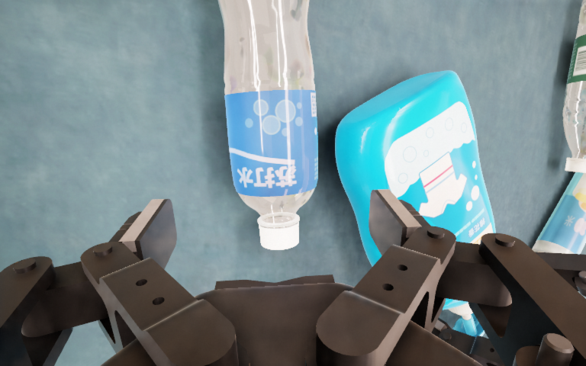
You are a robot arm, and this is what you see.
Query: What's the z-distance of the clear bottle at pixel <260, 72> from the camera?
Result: 21.0 cm
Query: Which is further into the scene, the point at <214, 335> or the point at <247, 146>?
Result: the point at <247, 146>
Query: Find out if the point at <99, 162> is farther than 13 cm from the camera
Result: yes
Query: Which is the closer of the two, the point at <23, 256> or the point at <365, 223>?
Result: the point at <23, 256>
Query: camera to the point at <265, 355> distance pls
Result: 6.7 cm
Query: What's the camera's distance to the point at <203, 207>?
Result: 26.7 cm
